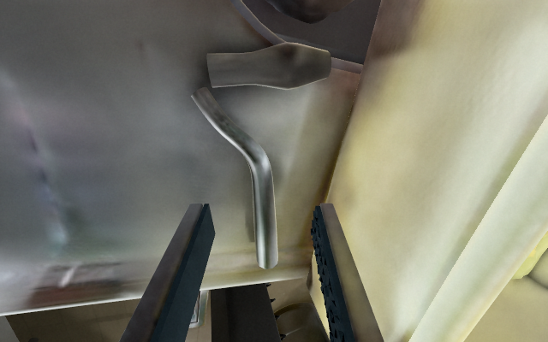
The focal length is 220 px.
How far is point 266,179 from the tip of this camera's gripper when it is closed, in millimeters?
19

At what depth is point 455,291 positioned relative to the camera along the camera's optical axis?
2.65 inches

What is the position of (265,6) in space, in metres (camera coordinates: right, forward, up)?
(-0.011, 0.302, 0.226)

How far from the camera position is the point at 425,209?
0.085 meters

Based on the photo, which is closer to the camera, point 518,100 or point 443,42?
point 518,100

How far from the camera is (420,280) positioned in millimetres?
86

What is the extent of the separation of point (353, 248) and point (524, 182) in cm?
8.5

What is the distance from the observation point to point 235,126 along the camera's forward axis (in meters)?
0.095

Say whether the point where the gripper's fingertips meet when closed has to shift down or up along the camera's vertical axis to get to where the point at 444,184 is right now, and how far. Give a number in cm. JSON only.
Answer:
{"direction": "up", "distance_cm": 1.8}

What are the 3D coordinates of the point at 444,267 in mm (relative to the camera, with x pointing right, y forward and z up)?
(60, 77, -34)

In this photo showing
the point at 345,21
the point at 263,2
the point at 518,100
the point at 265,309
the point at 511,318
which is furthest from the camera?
the point at 265,309

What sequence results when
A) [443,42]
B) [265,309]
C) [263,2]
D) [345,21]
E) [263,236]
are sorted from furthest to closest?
1. [265,309]
2. [345,21]
3. [263,2]
4. [263,236]
5. [443,42]

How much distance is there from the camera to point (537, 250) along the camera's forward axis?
21.4 centimetres

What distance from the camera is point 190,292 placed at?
0.077 meters

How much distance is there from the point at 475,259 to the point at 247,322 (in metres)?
0.626

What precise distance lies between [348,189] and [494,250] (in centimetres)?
7.5

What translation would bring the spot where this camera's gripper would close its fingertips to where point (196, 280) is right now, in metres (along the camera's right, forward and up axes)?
(-0.023, -0.021, -0.018)

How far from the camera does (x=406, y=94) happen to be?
96mm

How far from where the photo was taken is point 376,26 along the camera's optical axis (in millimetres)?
116

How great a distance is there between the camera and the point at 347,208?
0.133m

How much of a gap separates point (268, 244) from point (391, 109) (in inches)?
3.91

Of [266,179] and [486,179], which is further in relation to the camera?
[266,179]

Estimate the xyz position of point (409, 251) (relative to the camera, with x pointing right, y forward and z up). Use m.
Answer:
(0.056, 0.091, -0.033)

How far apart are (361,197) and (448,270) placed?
0.165 feet

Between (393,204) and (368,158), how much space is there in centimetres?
2.8

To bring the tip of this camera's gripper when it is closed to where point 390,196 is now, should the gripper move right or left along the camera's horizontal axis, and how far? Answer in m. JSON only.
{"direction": "right", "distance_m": 0.060}

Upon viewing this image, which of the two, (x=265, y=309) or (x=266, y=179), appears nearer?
(x=266, y=179)
